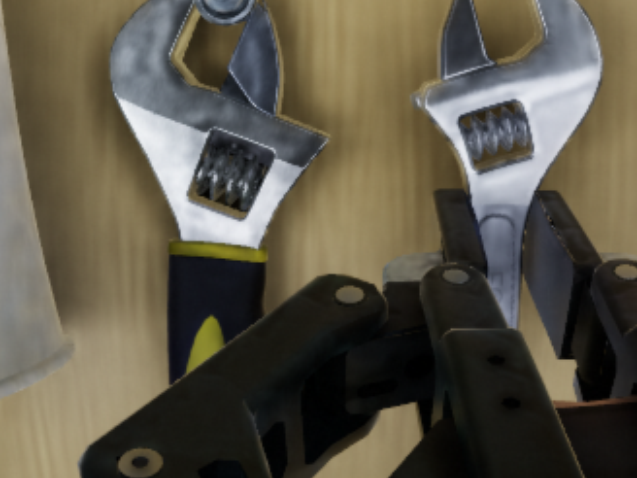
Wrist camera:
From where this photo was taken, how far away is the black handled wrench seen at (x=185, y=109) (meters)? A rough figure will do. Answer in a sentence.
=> The estimated depth of the black handled wrench seen at (x=185, y=109) from the camera is 0.17 metres.
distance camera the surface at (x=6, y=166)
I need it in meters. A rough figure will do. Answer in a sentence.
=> The surface at (x=6, y=166) has a depth from the camera of 0.15 metres.
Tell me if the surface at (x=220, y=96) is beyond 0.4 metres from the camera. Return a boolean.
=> false
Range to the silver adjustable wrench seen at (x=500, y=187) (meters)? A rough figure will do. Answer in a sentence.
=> Measured from the camera, the silver adjustable wrench seen at (x=500, y=187) is 0.16 metres away.
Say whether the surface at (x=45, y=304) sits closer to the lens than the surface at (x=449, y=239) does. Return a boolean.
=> false
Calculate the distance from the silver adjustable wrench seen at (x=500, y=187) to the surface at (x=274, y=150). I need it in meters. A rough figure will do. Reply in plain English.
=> Straight-line distance, the silver adjustable wrench seen at (x=500, y=187) to the surface at (x=274, y=150): 0.05 metres.
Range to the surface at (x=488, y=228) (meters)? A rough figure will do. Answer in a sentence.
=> From where the picture was taken, the surface at (x=488, y=228) is about 0.17 metres away.
